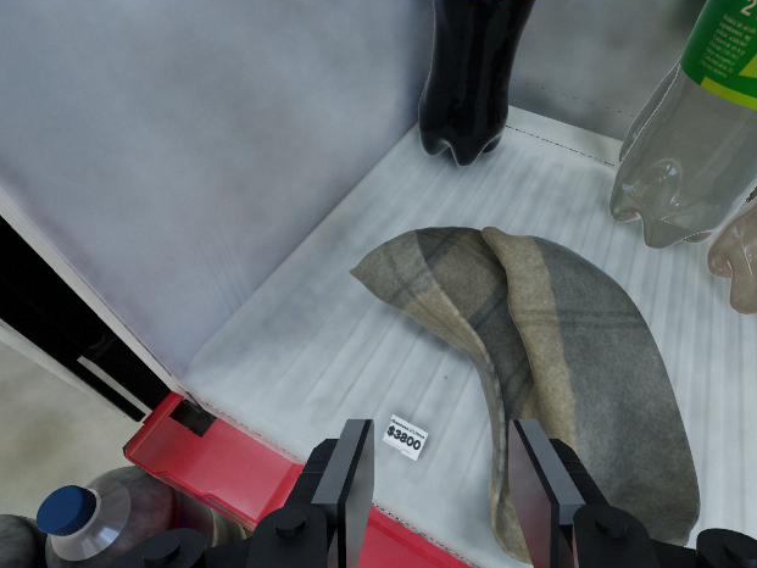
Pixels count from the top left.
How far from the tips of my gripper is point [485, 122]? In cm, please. 31.7
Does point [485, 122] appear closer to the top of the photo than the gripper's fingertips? yes
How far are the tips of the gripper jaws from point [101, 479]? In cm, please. 38.7
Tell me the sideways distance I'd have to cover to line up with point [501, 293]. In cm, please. right: 4.7
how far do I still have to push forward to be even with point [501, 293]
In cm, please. 18.3
